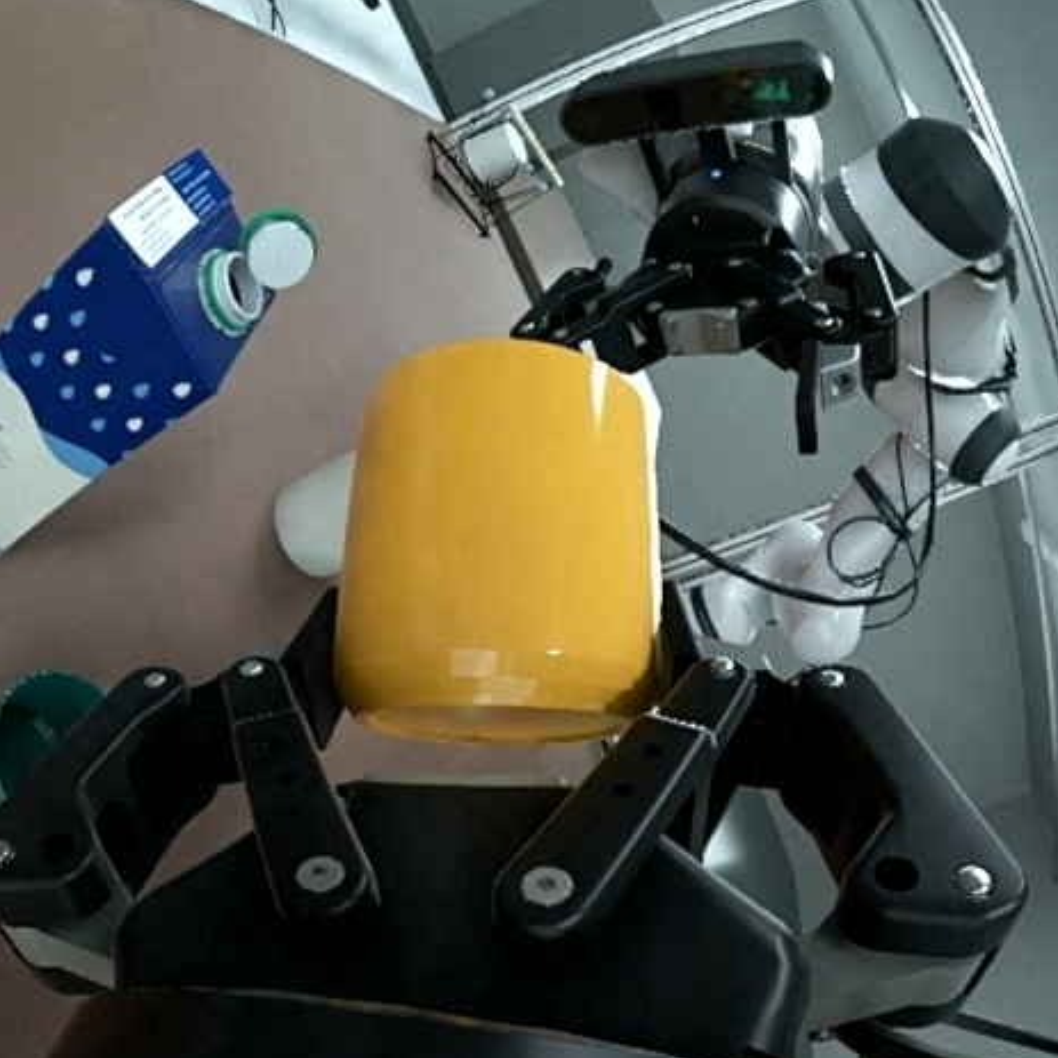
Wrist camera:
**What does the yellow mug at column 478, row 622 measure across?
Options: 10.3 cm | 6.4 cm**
6.4 cm

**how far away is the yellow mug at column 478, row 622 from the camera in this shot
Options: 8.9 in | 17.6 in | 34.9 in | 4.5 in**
4.5 in

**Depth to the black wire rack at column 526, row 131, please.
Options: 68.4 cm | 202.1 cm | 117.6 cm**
117.6 cm

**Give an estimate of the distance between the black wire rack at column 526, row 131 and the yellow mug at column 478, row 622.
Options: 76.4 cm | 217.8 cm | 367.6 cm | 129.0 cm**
129.0 cm

